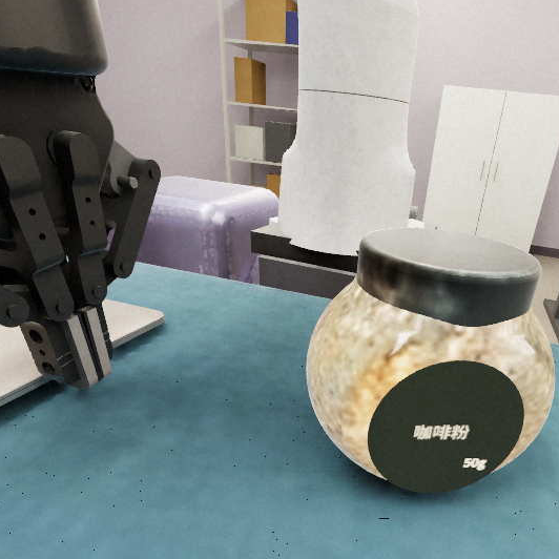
[INFO] farther-by the point at column 112, row 145 vs the clear jar near column 441, row 415 (cm): 9
[INFO] the point at column 467, row 405 depth value (cm): 13
[INFO] front-most of the point at column 156, row 509, the point at column 492, row 401: point at column 492, row 401
